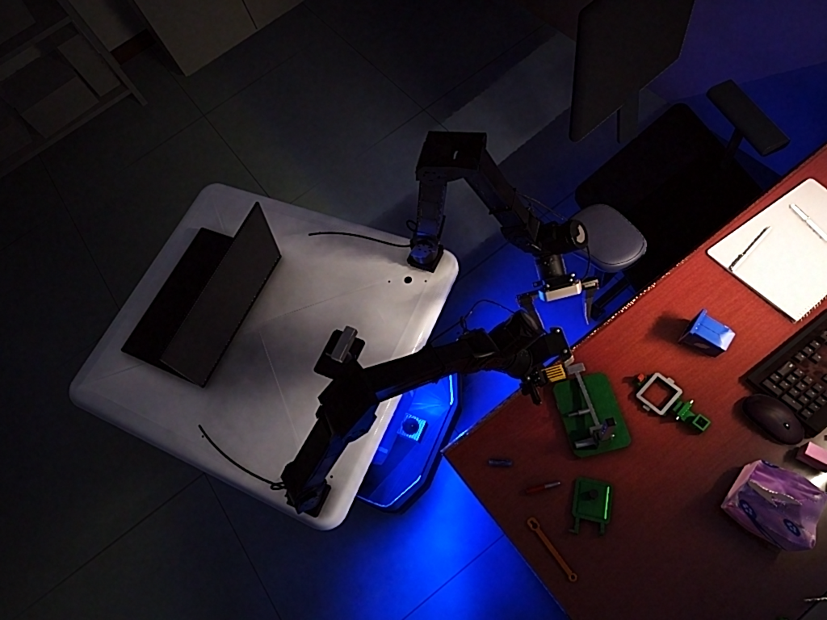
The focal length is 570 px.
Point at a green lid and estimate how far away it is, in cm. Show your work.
Pixel: (585, 500)
Edge pixels: (572, 505), (610, 511)
Span in the image = sqrt((610 - 572)**2 + (511 - 505)**2) = 38 px
True span ~ 6.7 cm
Distance from the camera = focal length * true span / span in the image = 570 * 6.7 / 38 = 100.5 cm
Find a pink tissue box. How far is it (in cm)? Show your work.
Pixel: (791, 524)
Edge pixels: (761, 537), (796, 473)
Span in the image = sqrt((796 - 761)**2 + (537 - 473)**2) = 73 px
True span ~ 12.4 cm
Distance from the camera = focal length * true span / span in the image = 570 * 12.4 / 73 = 96.8 cm
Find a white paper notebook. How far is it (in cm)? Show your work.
Pixel: (782, 257)
Edge pixels: (759, 213), (821, 300)
Span in the image = sqrt((821 - 759)**2 + (300 - 213)**2) = 107 px
True span ~ 22.6 cm
Distance from the camera = focal length * true span / span in the image = 570 * 22.6 / 107 = 120.4 cm
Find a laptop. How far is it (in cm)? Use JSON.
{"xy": [216, 282], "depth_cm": 117.0}
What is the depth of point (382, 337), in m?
1.303
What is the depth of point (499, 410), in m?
1.165
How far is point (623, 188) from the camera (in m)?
1.673
